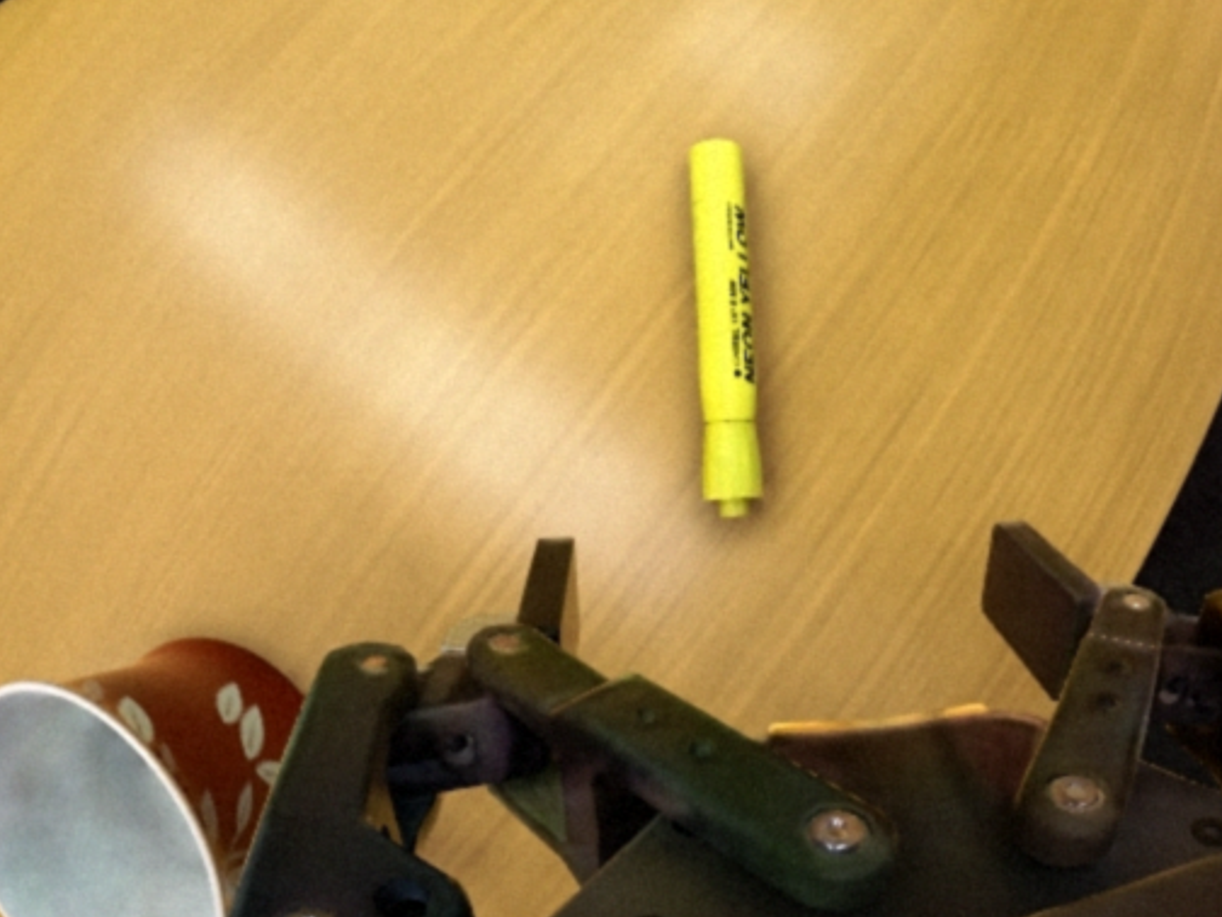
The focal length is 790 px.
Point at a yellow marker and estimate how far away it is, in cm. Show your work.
Location: (731, 372)
Endpoints: (714, 140), (730, 421)
Span in the image = √((730 − 714)² + (421 − 140)²) = 281 px
Physical span ≈ 9.1 cm
Distance = focal length × physical span / span in the image = 790 × 9.1 / 281 = 25.6 cm
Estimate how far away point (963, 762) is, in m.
0.083
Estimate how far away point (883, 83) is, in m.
0.276
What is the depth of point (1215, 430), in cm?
105.8
